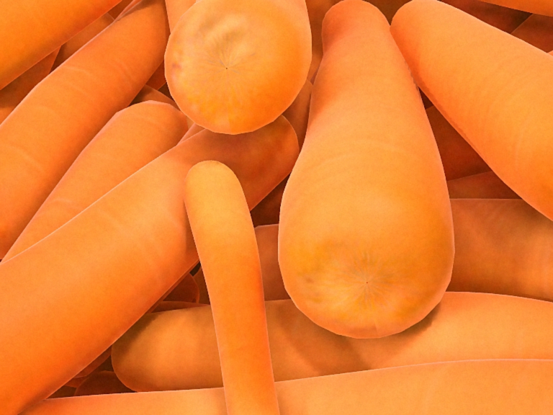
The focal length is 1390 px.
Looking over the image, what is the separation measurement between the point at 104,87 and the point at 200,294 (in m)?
0.092

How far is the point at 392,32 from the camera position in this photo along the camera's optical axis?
0.514m

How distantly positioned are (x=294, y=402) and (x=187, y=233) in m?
0.089

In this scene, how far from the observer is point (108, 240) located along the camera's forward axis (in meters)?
0.437

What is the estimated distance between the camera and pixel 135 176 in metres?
0.456

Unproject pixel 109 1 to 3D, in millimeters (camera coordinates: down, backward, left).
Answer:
(-85, -573, 69)

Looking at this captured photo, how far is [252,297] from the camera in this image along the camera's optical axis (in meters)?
0.402

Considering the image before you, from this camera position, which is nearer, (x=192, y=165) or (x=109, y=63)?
(x=192, y=165)

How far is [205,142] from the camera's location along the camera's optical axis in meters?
0.461

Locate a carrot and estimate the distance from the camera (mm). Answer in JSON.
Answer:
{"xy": [356, 200], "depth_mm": 375}

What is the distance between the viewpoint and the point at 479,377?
1.154 ft

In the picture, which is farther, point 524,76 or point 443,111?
point 443,111

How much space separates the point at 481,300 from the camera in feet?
1.313

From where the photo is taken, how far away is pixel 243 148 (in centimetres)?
46.1

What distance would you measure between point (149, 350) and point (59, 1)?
0.590 feet

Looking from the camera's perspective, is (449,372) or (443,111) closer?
(449,372)

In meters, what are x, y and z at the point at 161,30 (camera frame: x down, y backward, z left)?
(-0.075, -0.585, 0.048)

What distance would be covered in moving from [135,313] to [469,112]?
0.404ft
